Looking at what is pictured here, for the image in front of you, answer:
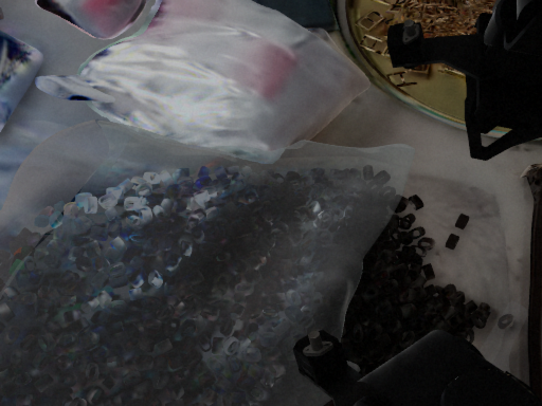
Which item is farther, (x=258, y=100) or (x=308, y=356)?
(x=258, y=100)

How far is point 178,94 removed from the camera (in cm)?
106.3

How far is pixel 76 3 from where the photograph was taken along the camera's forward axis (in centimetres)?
108.7

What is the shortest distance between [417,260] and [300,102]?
175mm

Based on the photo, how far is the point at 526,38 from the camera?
0.86 metres

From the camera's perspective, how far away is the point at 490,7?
123.2 centimetres

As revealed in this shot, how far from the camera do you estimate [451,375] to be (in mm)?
653

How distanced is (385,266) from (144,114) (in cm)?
25.0

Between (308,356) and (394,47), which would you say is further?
(394,47)

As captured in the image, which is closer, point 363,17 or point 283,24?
point 283,24

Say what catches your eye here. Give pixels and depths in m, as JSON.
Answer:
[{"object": "round gold tray", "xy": [444, 99], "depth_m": 1.169}]

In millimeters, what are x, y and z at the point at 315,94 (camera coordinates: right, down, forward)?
(40, -98, 1084)

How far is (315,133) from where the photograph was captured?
3.648 ft

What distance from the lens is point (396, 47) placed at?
91.5cm

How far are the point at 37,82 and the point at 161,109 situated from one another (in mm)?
113

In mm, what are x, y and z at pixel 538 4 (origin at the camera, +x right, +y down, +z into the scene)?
(187, -139, 844)

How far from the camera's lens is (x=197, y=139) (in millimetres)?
1037

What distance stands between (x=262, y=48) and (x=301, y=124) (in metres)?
0.08
